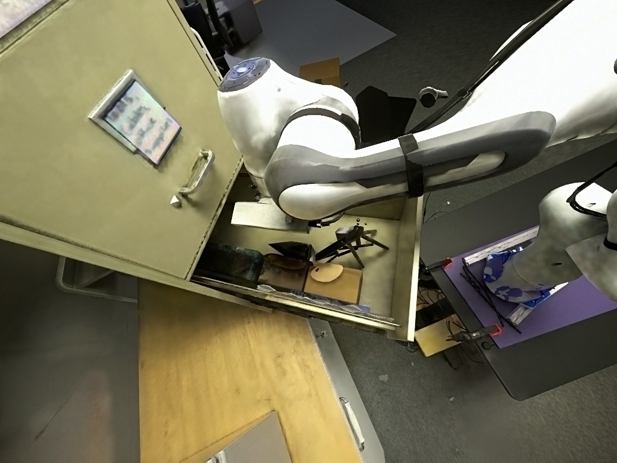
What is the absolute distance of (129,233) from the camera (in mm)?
311

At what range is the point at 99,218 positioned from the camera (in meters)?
0.276

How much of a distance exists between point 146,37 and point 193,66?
7.8 cm

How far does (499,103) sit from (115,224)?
1.413 feet

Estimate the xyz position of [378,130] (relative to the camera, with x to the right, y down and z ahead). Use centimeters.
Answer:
(48.7, -70.0, 153.9)

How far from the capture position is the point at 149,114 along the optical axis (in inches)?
12.18

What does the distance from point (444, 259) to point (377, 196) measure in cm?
77.7

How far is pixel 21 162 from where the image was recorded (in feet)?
0.695

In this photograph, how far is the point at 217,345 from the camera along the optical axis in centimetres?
79.1

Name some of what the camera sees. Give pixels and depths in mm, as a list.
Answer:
- small black tripod (335, 246): 472 mm
- paper label (133, 105): 291 mm

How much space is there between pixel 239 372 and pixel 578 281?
1139mm

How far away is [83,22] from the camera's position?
239 mm

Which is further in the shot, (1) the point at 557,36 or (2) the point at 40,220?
(2) the point at 40,220

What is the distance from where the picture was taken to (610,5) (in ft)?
0.510

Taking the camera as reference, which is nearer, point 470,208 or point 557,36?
point 557,36

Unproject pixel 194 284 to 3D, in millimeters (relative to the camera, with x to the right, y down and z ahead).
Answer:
(-224, 103, 435)

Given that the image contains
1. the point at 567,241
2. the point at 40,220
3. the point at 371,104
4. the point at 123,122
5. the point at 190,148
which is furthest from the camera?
the point at 371,104

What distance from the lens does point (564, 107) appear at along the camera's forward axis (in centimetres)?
16.7
